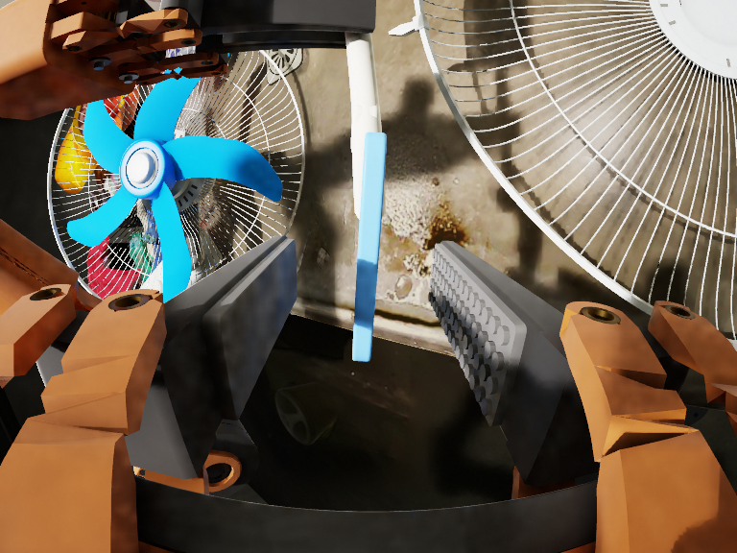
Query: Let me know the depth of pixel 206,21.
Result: 9.3 cm
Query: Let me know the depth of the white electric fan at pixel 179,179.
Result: 38.4 cm
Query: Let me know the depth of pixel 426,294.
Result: 31.8 cm
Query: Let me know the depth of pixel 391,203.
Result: 33.0 cm
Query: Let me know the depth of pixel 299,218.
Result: 43.2 cm
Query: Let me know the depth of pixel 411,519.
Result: 1.8 cm
